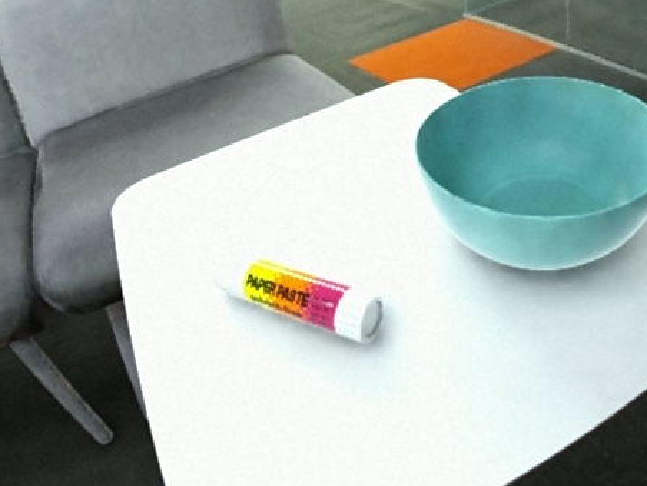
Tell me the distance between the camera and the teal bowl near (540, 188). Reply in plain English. The camera sees the teal bowl near (540, 188) at a depth of 39.2 cm.
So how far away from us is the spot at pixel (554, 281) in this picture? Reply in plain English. In this image, the depth of the spot at pixel (554, 281) is roughly 32.8 cm.
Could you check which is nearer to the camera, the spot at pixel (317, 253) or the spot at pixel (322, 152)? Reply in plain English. Of the spot at pixel (317, 253) and the spot at pixel (322, 152), the camera is closer to the spot at pixel (317, 253).
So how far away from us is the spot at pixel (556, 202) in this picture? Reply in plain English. The distance between the camera and the spot at pixel (556, 202) comes out to 37.6 cm.
